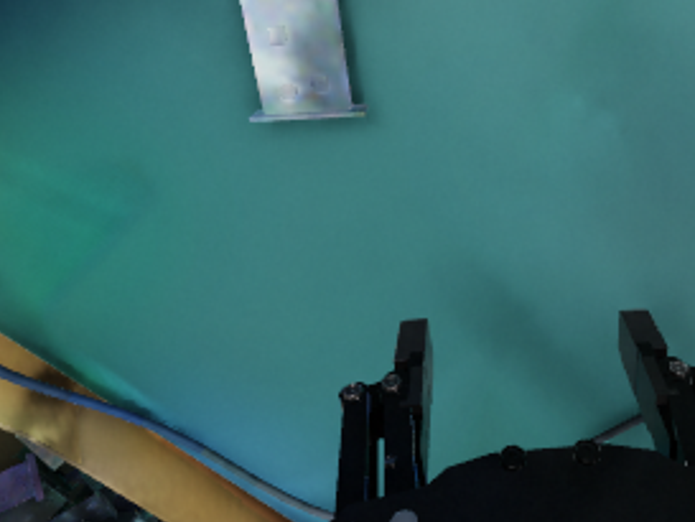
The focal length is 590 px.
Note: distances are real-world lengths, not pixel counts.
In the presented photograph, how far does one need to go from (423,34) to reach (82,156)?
0.15 meters

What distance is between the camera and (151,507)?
0.35m

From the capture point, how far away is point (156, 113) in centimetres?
25.4

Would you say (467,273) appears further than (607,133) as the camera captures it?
Yes

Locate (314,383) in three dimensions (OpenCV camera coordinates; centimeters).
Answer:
(-1.2, 6.0, 32.0)

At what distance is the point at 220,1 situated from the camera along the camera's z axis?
0.740 feet

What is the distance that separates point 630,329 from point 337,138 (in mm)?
141

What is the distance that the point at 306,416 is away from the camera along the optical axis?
333 mm

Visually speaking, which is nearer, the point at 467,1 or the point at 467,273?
the point at 467,1

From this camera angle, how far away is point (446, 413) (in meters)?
0.32

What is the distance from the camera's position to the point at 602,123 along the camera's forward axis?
0.22 meters

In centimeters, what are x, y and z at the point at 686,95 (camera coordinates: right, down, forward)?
(13.8, -6.7, 21.0)

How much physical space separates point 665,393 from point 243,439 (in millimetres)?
256

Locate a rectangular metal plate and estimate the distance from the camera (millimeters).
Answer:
(291,67), 225 millimeters

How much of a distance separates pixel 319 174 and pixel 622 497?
0.18m

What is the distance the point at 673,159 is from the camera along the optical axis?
0.23 meters

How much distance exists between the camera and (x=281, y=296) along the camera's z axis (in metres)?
0.29
